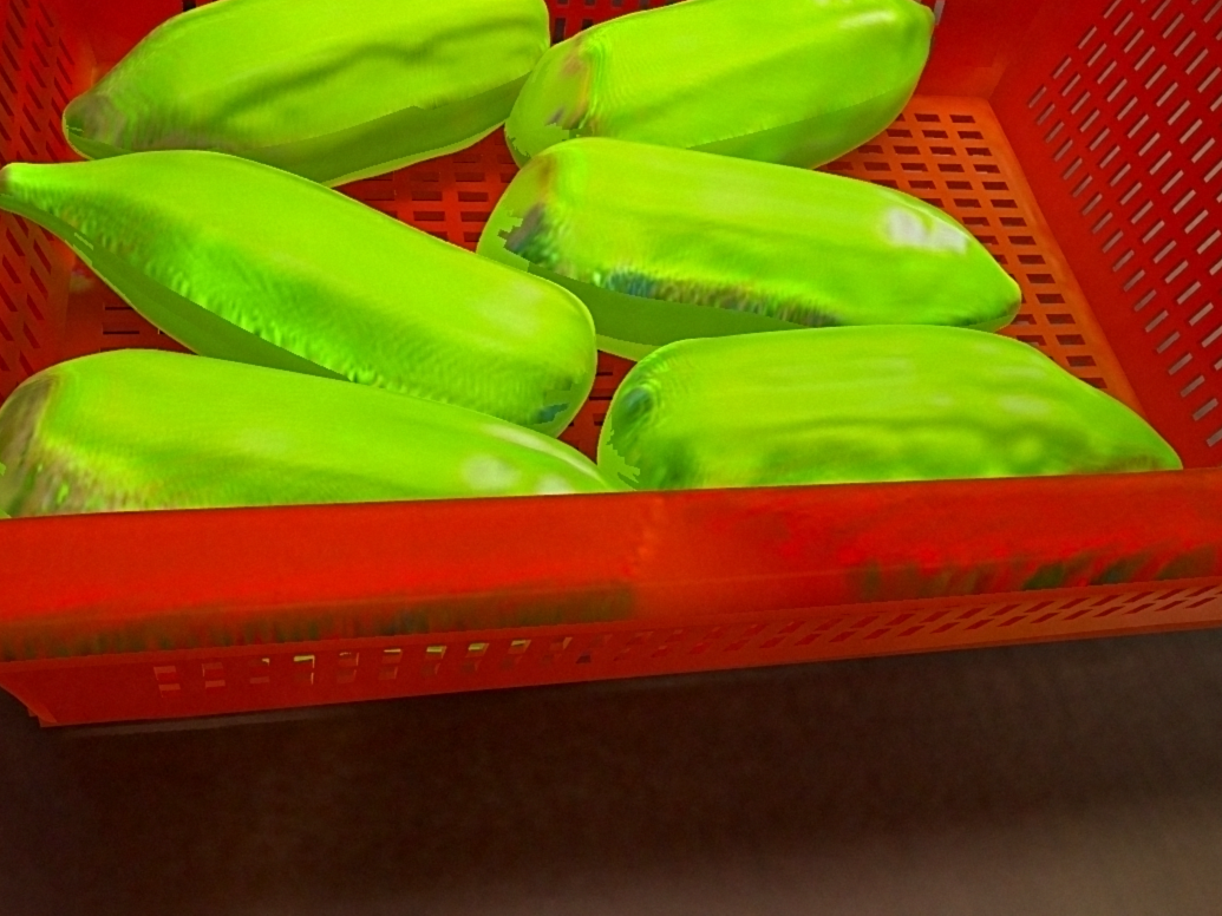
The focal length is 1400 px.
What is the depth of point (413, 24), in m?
0.329
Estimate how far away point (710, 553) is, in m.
0.181
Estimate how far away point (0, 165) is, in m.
0.286
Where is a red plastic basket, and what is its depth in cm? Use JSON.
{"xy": [82, 621], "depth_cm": 15.8}
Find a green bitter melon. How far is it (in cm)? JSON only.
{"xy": [215, 74], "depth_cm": 30.6}
